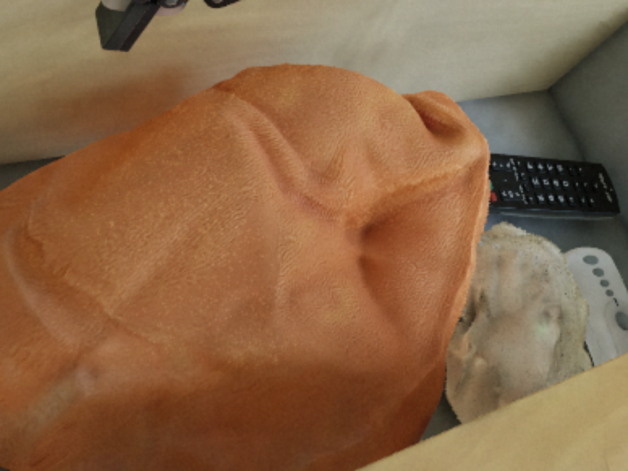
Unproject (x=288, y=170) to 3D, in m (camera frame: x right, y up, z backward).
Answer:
(-0.013, 0.033, -0.564)

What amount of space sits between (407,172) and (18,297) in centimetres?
20.7

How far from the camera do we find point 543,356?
2.315 ft

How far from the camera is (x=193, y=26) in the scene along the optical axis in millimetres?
590

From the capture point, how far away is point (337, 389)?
535 millimetres

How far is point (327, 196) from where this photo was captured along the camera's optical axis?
57.2cm

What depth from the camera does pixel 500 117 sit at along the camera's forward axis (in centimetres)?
90.6

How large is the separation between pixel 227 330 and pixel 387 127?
149 mm

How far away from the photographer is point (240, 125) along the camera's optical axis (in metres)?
0.559

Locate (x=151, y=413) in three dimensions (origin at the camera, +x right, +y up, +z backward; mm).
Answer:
(-76, -83, -528)

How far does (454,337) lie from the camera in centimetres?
72.3

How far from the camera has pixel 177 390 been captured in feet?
1.702

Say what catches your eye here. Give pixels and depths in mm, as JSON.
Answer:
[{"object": "black remote control", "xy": [572, 183], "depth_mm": 869}]

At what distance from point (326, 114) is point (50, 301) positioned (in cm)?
16.8
